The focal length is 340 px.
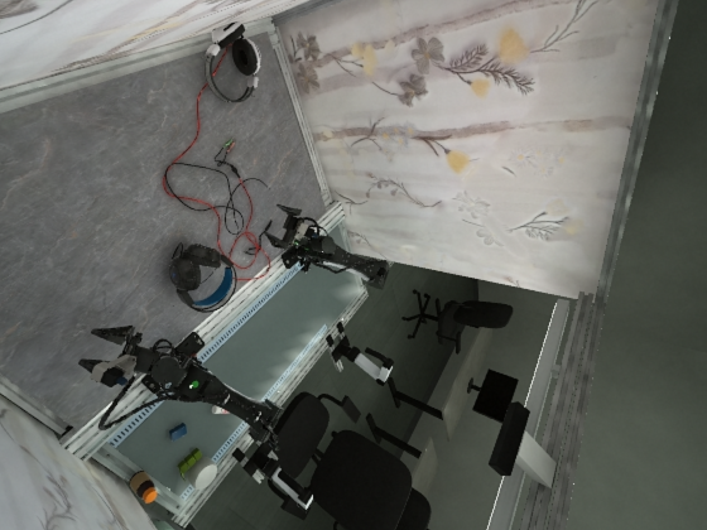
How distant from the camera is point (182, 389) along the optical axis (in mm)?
816

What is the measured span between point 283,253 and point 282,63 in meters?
0.70

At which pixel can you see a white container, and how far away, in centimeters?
(205,472), 115.3 centimeters

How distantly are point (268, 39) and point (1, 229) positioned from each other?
3.039 ft

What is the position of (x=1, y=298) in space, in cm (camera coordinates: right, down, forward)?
(-76.6, 7.2, 70.0)

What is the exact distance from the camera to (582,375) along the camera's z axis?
3.183 feet

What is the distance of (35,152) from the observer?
69.7 centimetres

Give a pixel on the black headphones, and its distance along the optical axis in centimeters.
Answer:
(182, 279), 92.4 centimeters

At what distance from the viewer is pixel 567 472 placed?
81.5 centimetres

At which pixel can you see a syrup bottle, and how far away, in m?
[145,487], 0.974 m

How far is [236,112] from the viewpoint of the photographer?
1.06 metres

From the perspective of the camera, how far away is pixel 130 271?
89.9 centimetres

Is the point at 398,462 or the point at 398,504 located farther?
the point at 398,462

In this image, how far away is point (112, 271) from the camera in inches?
34.02

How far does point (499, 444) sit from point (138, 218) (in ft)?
3.46

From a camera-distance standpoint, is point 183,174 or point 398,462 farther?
point 398,462

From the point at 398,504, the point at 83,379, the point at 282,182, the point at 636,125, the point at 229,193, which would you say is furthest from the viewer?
the point at 398,504

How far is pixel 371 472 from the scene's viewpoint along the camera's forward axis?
6.939 feet

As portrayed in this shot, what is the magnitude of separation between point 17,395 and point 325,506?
5.893 ft

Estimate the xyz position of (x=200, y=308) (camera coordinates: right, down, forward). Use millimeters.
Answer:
(-488, 136, 1049)

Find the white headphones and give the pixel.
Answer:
(243,52)
